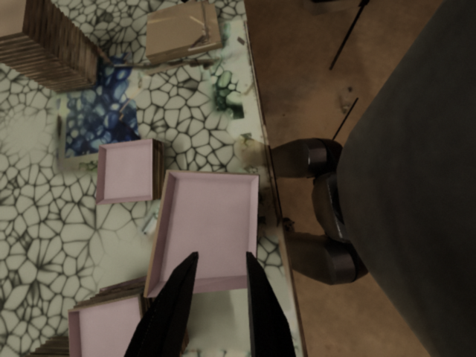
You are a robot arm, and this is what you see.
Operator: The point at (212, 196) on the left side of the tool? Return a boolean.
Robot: true
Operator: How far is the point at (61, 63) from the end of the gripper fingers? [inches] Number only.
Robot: 17.7
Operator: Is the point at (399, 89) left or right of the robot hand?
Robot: right
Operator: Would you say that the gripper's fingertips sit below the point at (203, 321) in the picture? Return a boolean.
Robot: false
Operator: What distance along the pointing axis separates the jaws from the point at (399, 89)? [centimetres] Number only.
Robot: 0.6
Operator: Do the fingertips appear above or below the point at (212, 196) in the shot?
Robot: below
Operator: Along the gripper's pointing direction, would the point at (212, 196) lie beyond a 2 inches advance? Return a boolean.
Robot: true
